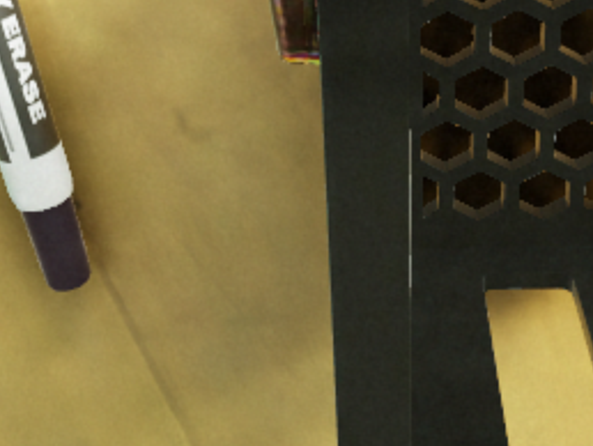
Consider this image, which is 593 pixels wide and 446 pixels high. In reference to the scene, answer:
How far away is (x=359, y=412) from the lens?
17.0cm

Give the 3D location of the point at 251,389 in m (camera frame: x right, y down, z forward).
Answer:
(-0.014, 0.051, 0.345)

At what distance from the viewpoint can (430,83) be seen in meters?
0.29

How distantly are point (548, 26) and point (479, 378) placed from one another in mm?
88

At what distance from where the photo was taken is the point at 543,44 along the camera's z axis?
0.889 feet

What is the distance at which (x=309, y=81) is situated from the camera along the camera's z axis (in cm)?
29.2

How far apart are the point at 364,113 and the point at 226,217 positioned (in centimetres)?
17.4

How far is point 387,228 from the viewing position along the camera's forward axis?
0.15 m

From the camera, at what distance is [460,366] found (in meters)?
0.26

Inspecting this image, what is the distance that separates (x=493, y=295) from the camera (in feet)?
1.06

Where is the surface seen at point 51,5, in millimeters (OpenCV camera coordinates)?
(-64, -57, 284)

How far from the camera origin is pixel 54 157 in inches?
11.50

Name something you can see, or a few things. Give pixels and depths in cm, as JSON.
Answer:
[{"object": "marker pen", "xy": [10, 67], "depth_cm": 27.6}]

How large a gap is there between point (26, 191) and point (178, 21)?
6.1cm
